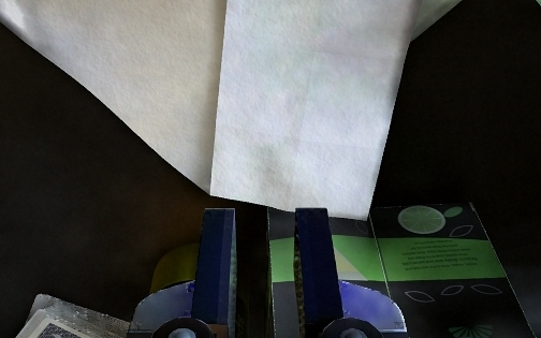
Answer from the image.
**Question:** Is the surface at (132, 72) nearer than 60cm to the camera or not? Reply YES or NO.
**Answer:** YES

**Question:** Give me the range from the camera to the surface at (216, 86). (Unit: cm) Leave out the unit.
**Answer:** 29.9

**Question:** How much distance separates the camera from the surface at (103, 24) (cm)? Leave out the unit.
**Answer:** 28.1

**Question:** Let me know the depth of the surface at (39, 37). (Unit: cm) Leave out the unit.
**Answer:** 28.4

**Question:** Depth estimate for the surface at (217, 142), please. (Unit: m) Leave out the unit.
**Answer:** 0.309

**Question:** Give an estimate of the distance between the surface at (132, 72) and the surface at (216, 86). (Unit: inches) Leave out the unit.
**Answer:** 1.6

